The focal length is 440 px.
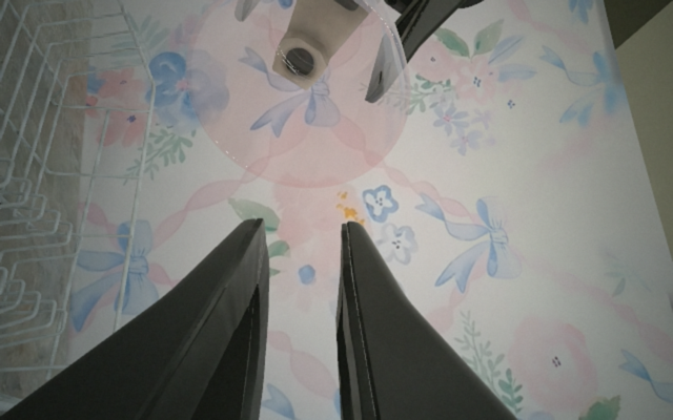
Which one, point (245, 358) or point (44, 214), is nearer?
point (245, 358)

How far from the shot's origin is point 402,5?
272 mm

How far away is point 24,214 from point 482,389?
23.26 inches

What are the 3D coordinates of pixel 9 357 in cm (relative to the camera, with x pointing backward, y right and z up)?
(-46.6, -34.6, -15.6)

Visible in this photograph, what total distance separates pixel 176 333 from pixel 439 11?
0.210 metres

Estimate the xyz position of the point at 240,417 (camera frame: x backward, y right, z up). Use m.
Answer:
(-0.079, -0.017, -0.037)

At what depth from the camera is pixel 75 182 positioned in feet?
2.061

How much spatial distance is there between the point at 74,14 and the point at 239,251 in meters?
0.745

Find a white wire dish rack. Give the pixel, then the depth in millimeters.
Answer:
[11, 323], 360 millimeters

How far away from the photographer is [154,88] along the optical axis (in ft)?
2.058

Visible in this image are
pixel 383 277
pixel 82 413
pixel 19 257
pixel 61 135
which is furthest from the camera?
pixel 61 135

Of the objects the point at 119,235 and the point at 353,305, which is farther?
the point at 119,235

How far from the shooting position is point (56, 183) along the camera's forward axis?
57.6 centimetres

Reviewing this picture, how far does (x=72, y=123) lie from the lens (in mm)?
627

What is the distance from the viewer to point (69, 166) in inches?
24.21

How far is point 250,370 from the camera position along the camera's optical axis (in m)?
0.084

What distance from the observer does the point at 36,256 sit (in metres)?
0.523

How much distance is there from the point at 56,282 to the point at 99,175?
0.504 ft
